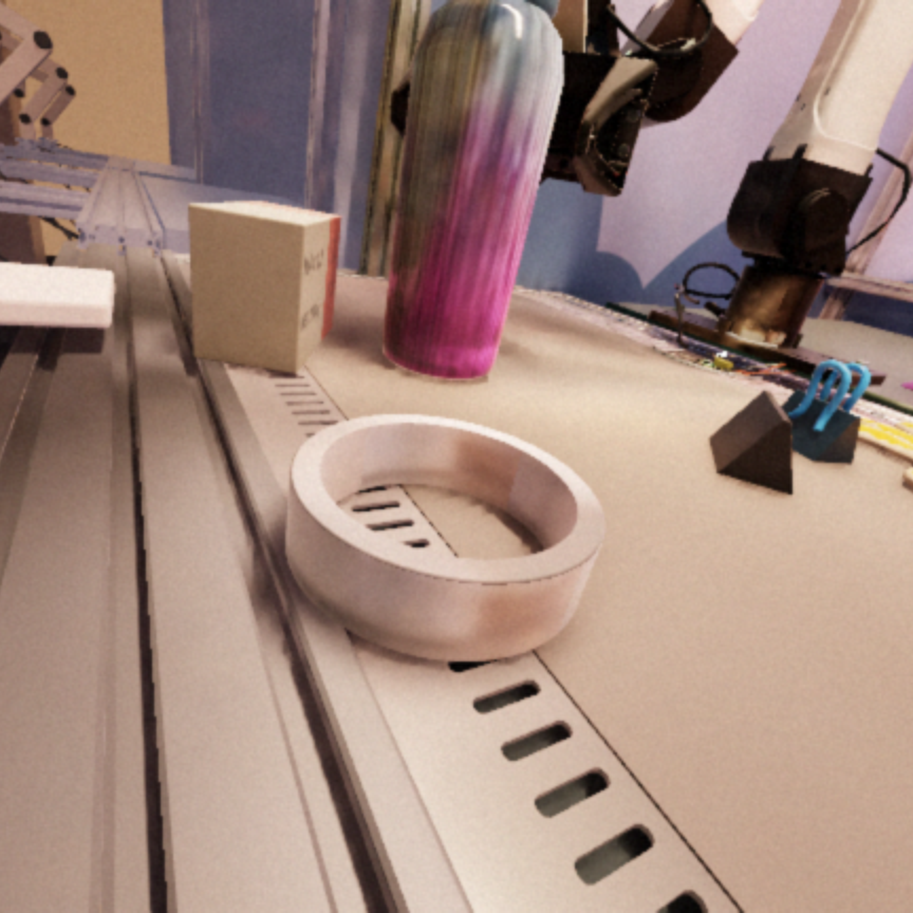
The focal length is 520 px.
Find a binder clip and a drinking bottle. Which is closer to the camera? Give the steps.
Binder clip: at (816, 417), depth ≈ 28.5 cm
Drinking bottle: at (453, 165), depth ≈ 24.7 cm
Compare the depths: 24.7 < 28.5
Closer: drinking bottle
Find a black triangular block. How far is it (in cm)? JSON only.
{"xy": [749, 440], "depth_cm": 23.8}
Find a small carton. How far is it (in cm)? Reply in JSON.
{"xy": [284, 261], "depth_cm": 24.1}
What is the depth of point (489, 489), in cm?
18.3
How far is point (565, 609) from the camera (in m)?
0.127
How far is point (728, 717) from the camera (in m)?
0.119
